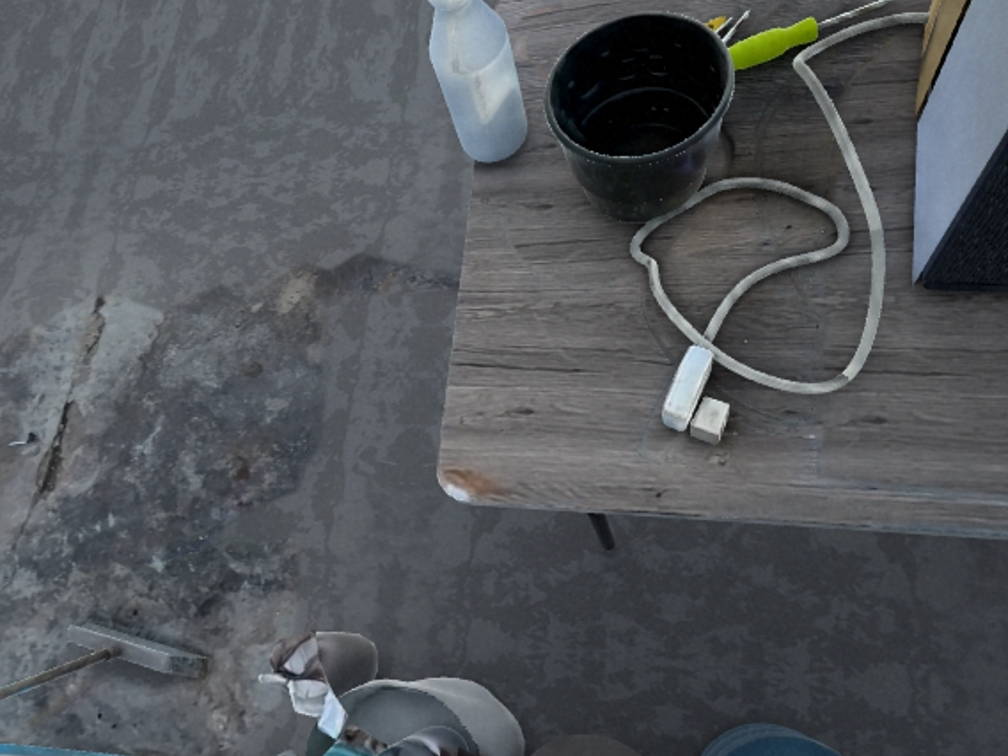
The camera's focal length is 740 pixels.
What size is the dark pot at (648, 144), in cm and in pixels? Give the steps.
True span ≈ 18.1 cm
Edges: (606, 21), (691, 196)
Span in the image = √((691 − 606)² + (196 − 21)²) = 195 px
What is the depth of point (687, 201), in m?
0.753
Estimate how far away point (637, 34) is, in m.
0.709
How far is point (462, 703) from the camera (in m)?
1.089
